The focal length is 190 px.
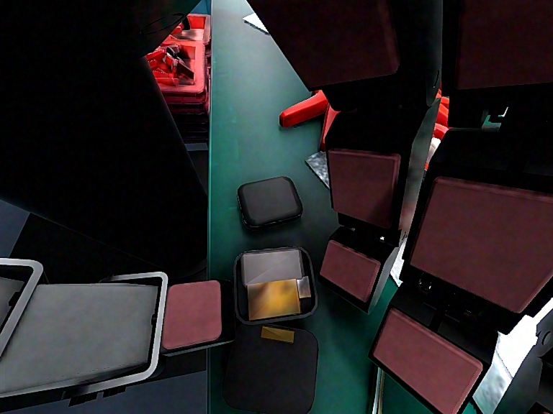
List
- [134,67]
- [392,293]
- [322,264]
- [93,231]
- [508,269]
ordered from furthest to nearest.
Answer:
[93,231], [134,67], [392,293], [322,264], [508,269]

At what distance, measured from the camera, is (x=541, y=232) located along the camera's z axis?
0.037 meters

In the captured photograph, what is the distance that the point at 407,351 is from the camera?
6.4 centimetres

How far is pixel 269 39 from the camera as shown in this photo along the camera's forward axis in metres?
0.251

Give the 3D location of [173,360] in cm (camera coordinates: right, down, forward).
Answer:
(-18.7, 27.8, 35.1)

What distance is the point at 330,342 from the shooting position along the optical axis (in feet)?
0.336

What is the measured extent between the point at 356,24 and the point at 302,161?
126mm

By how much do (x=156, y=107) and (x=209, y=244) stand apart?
0.458 ft

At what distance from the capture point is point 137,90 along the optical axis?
14.7 cm

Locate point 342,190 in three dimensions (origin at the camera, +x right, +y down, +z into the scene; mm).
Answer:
(26, -6, 76)

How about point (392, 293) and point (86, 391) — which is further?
point (392, 293)

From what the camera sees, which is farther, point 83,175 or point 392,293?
point 83,175

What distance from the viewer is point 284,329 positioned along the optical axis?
0.290 feet

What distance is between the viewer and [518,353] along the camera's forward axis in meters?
0.103

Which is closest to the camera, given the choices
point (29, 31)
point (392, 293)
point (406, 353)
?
point (29, 31)

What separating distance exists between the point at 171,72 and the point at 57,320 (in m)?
0.574

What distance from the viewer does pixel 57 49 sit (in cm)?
1.6

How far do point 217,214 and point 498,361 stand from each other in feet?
0.581

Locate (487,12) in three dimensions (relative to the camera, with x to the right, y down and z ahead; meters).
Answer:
(0.025, -0.023, 0.023)

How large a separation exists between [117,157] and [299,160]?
14.4cm

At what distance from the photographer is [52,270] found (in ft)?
1.315

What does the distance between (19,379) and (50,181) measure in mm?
140
